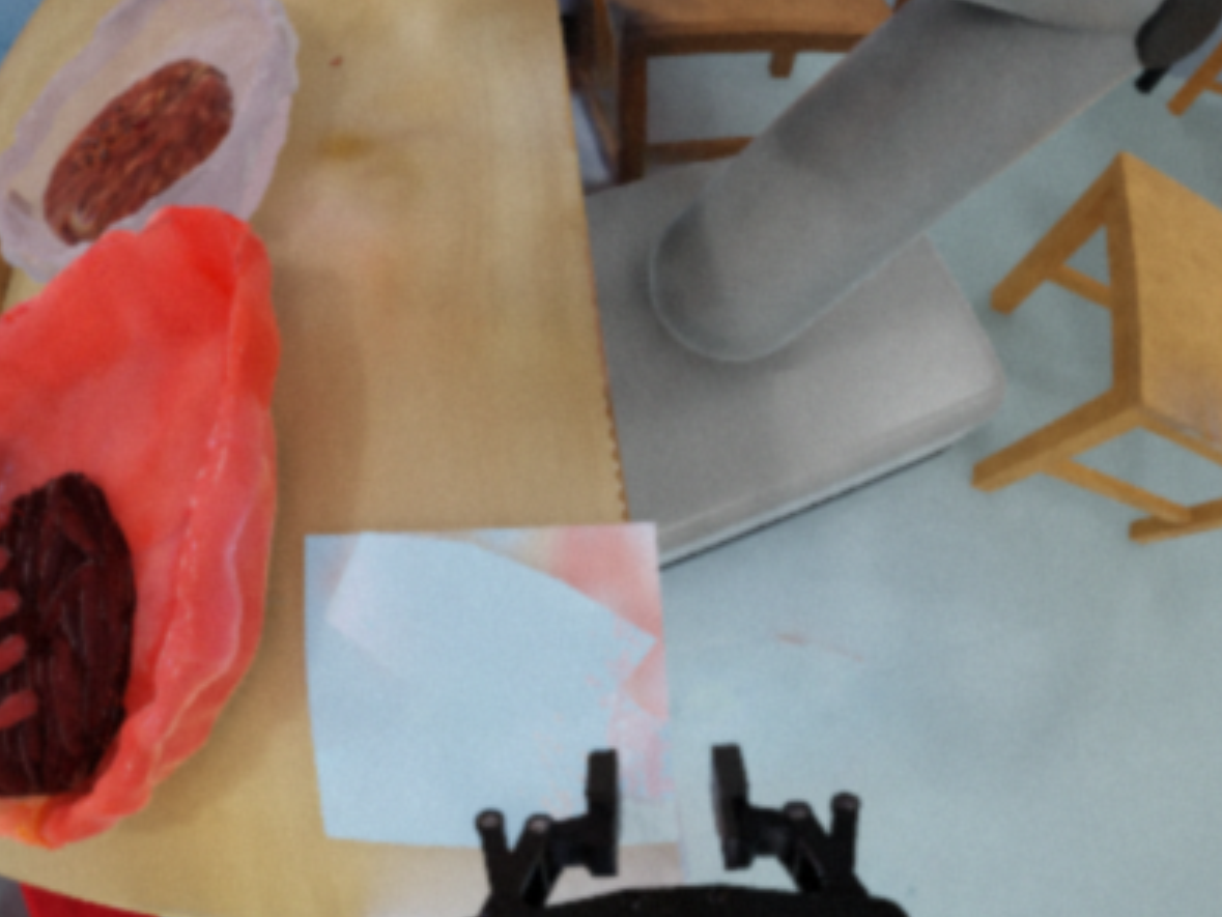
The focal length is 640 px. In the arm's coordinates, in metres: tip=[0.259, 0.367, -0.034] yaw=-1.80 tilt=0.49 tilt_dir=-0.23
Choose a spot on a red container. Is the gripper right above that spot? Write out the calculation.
Red container: at (113, 368)
Going straight down, the gripper lands at: (661, 751)
Error right in the picture ≈ -0.249 m
Error up in the picture ≈ 0.152 m
Picture right, in the arm's axes = (cos(yaw), sin(yaw)) = (cos(-1.80), sin(-1.80)) = (-0.227, -0.974)
Picture up, in the arm's axes = (-sin(yaw), cos(yaw)) = (0.974, -0.227)
Move = error right · picture right + error up · picture up = -0.249 · (-0.227, -0.974) + 0.152 · (0.974, -0.227) = (0.205, 0.208) m
Target = tip + move = (0.259, 0.367) + (0.205, 0.208) = (0.464, 0.575) m
Length of the move = √(0.205² + 0.208²) = 0.292 m
Lined up (within 0.02 m)? 0.292 ≥ 0.02, so no
